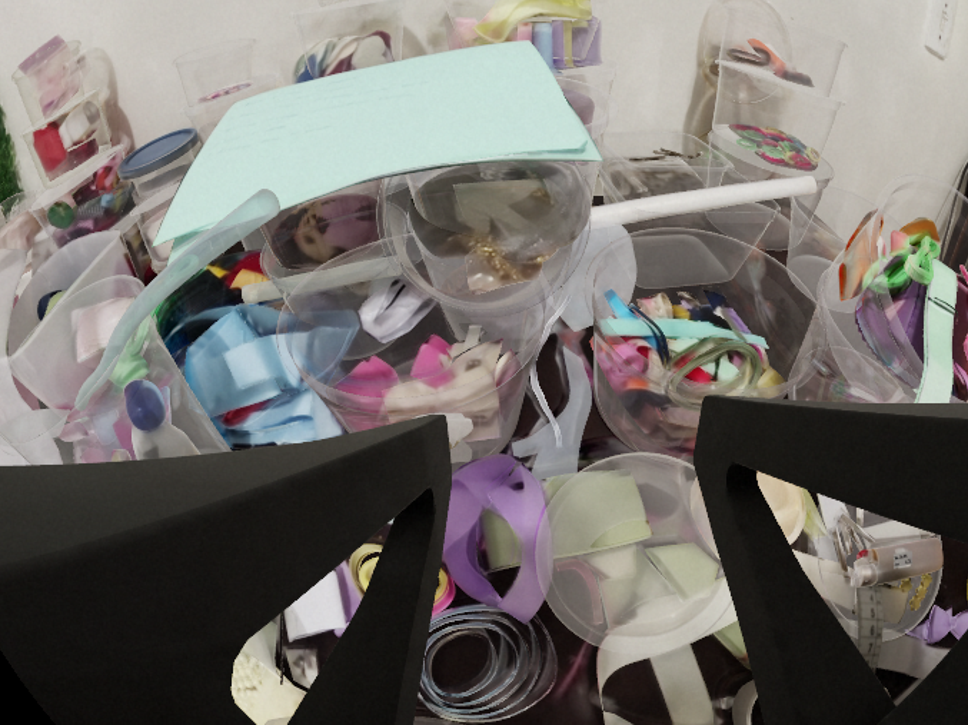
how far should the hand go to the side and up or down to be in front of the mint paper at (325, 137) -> 0.107m left; 0.078m up
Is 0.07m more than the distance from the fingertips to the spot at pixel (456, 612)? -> no
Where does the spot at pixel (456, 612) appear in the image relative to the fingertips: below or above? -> below
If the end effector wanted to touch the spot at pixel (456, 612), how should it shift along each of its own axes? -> 0.047m left; 0.152m down; 0.073m forward
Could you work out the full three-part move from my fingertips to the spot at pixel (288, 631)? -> 0.137m left; 0.161m down; 0.047m forward
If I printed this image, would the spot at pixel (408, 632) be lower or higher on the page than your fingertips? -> lower
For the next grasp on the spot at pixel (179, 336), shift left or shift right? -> left
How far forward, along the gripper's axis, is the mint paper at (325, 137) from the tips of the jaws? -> approximately 0.127m
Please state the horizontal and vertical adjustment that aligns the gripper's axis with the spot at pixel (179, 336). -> 0.284m left; 0.041m down
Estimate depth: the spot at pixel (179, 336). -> approximately 0.261m
